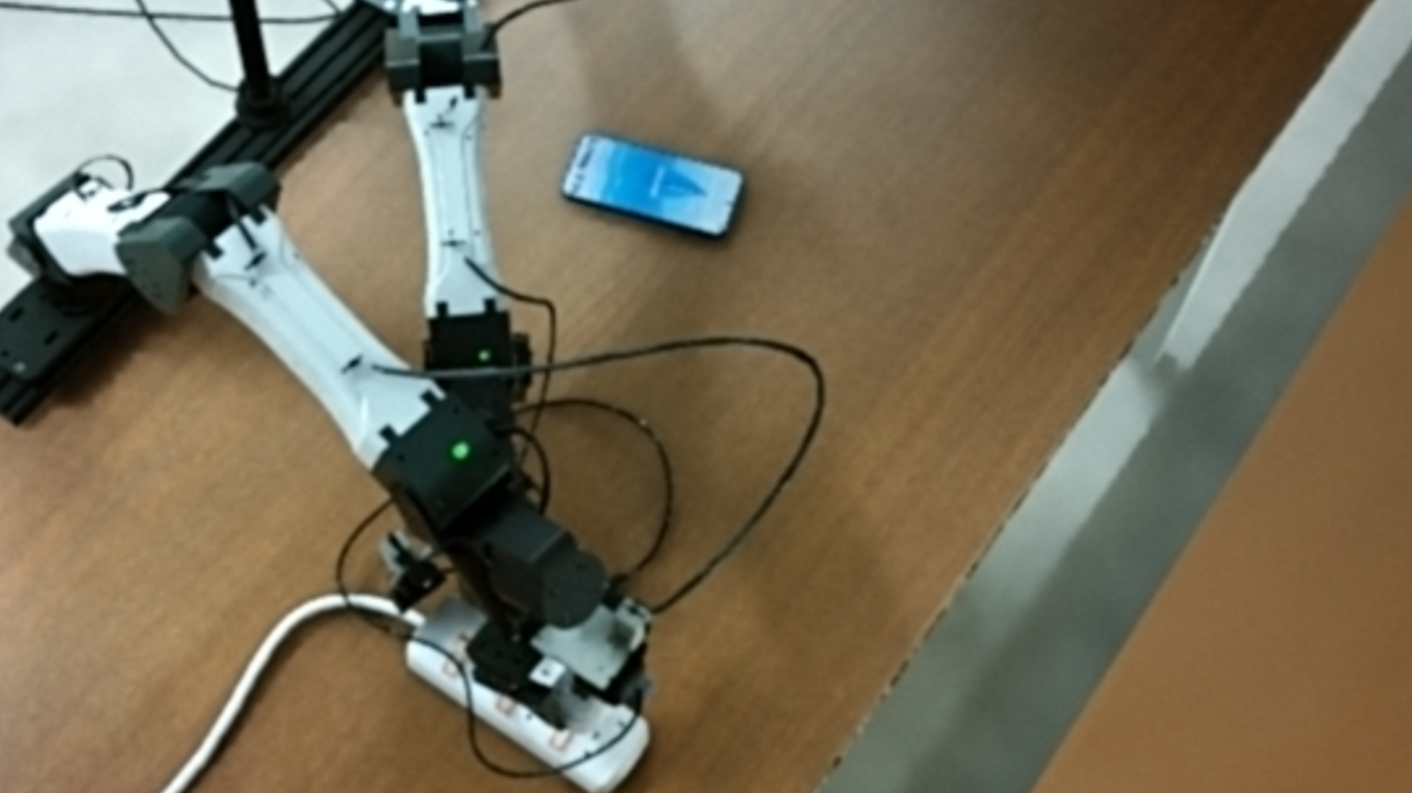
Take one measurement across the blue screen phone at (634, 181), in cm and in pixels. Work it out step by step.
Actual size ~ 15.9 cm
Endpoints: (571, 164), (735, 208)
Apparent size = sqrt((735 - 571)**2 + (208 - 164)**2) = 170 px
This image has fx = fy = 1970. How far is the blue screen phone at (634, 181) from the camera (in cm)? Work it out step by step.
Distance from the camera = focal length * actual size / apparent size = 1970 * 15.9 / 170 = 184.3 cm
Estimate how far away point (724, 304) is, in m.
1.774
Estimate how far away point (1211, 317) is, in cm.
268.5
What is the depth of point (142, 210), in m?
1.424
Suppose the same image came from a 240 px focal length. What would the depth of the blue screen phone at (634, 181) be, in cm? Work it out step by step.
Distance from the camera = focal length * actual size / apparent size = 240 * 15.9 / 170 = 22.4 cm
